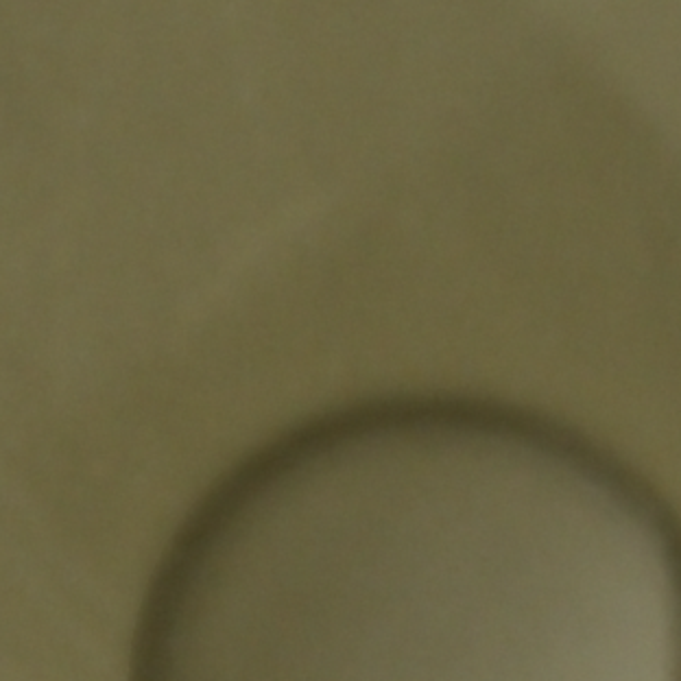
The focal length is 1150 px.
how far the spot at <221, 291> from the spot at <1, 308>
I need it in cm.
About 3 centimeters.
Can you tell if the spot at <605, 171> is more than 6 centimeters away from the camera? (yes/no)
Yes.
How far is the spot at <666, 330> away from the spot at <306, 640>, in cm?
About 5 centimeters.
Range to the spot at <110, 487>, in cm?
About 12 centimeters.
